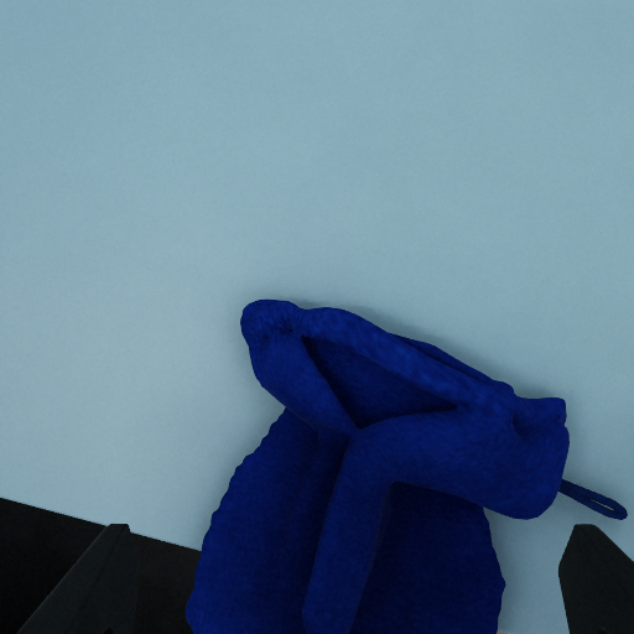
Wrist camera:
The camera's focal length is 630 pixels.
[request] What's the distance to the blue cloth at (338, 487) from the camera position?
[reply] Estimated at 0.20 m.
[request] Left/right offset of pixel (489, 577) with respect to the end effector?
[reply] Probably 0.06 m to the right.
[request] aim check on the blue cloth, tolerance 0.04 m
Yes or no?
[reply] no
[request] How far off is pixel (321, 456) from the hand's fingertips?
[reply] Something like 0.11 m.
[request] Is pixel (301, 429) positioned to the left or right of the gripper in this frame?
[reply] Left.
